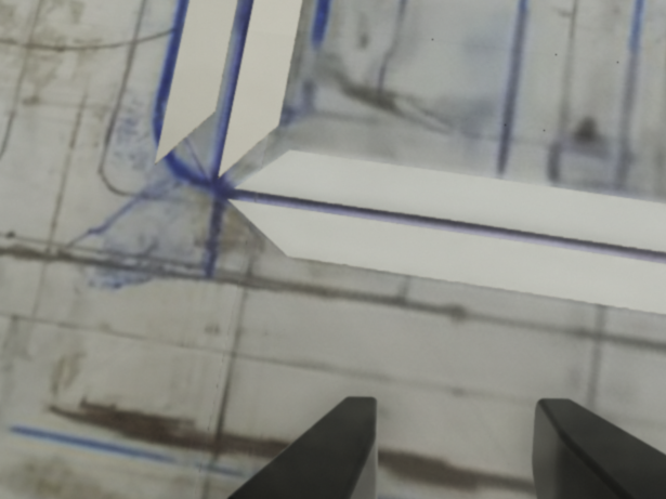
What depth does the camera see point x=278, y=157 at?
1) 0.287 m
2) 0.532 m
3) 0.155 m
3
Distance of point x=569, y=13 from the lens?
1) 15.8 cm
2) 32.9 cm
1
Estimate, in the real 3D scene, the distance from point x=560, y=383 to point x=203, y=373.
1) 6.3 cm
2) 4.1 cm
1
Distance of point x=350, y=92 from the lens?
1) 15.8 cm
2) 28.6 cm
1
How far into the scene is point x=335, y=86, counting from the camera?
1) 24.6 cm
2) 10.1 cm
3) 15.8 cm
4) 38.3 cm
3
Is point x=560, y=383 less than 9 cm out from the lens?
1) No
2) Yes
1
